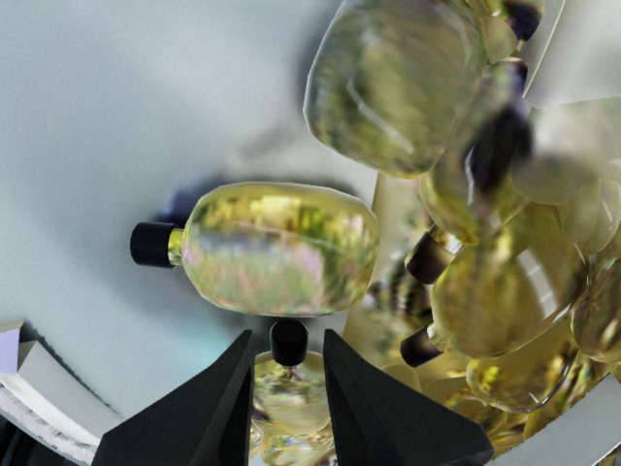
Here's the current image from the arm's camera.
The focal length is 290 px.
I'd like the distance from the camera to the perfume bottle at 247,249. (Unit: mm) Leave out the unit.

78

For the spot at 350,302 and the spot at 486,83, whose distance to the camera is larger?

spot at 350,302

Need depth of the spot at 290,113 from the camera. (Unit: mm) Leave out the unit.

86

What is the distance between the perfume bottle at 247,249 and the spot at 450,104, measured point to point? (Unit: mm) Leave out the unit.

67

From where the camera is, is the spot at 450,104 the more distant one compared to the spot at 455,279? Return a boolean.

False

The spot at 486,83 to the spot at 350,302, how far? (Unit: mm) Leave out the unit.

79

